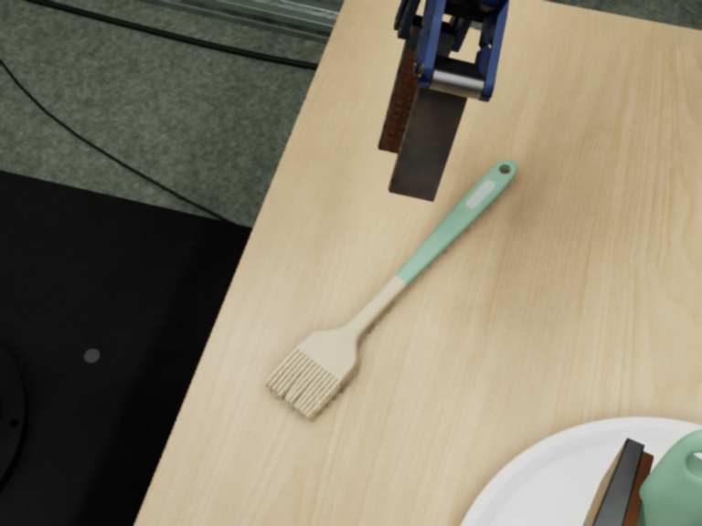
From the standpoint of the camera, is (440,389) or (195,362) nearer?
(440,389)

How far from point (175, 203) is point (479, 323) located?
0.83 metres

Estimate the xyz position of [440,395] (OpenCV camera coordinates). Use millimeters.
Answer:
(47, 70, 553)

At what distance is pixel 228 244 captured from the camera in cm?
86.7

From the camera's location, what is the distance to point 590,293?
58.4 centimetres

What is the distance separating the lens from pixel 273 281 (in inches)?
23.27

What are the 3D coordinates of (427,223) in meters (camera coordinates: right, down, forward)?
(0.044, -0.023, 0.610)

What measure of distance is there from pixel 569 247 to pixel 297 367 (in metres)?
0.17

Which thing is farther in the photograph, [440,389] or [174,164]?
[174,164]

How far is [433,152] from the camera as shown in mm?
479

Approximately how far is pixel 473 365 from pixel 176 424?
6.23 inches

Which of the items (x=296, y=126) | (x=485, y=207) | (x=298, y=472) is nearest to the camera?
(x=298, y=472)

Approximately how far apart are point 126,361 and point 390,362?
0.32 m

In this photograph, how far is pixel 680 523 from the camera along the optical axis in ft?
0.82

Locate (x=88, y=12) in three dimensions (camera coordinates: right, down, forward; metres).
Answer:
(-0.376, -0.359, 1.512)

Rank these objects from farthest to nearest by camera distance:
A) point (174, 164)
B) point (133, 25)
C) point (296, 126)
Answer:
point (133, 25)
point (174, 164)
point (296, 126)

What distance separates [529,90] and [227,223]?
314 mm

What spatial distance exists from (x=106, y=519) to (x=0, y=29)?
3.206ft

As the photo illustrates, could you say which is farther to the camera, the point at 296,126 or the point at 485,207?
the point at 296,126

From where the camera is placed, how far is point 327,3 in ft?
5.01

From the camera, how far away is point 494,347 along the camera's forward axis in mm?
567

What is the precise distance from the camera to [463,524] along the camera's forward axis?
503 mm

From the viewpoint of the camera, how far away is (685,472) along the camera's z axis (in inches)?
9.47
